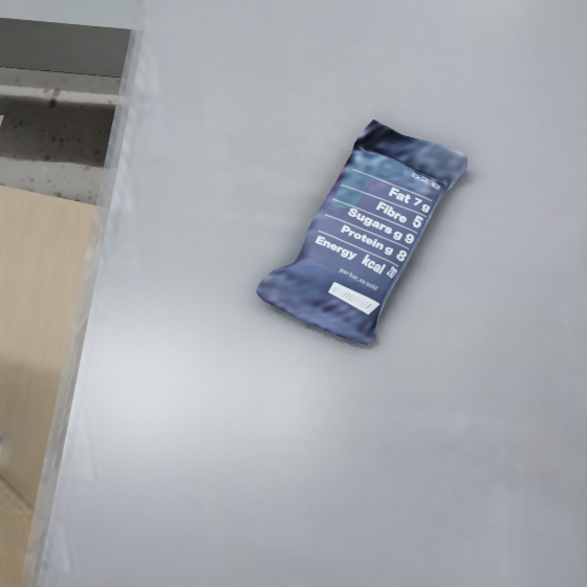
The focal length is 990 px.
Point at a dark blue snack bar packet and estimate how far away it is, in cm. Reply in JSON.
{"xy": [351, 288], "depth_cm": 54.3}
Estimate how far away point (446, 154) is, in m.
0.568
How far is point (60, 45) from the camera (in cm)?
118.6
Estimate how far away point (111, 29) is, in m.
1.140
